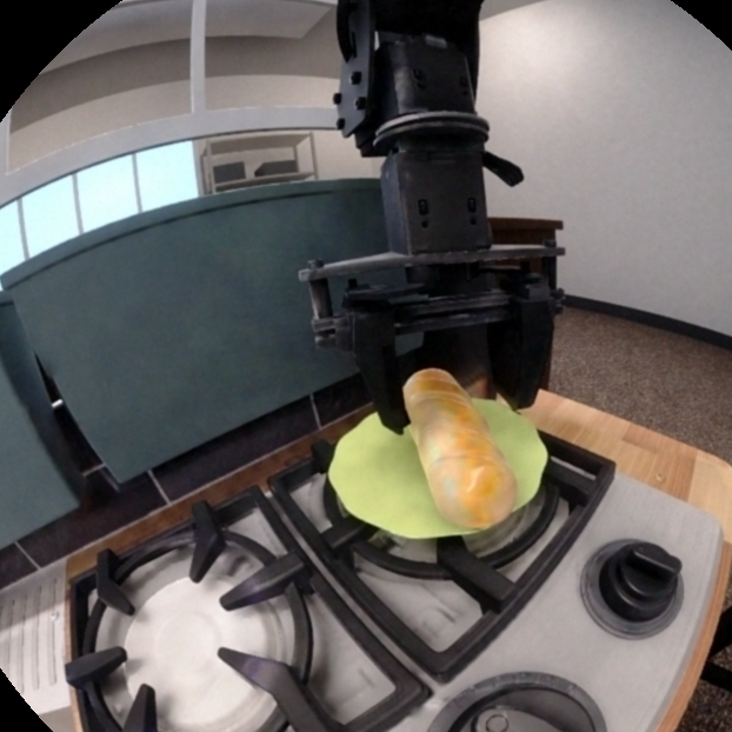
1. For this image, is point (418, 197) less than 7 inches away from the camera? Yes or no?
yes
2. For this image, is the stove knob at (650, 567) less than 1 inch away from the camera? Yes or no?
no
3. For this image, is point (54, 335) less than 2 inches away from the camera? Yes or no?
no
4. For this image, is the bread at (483, 496) less than 6 inches away from the camera? Yes or no?
yes
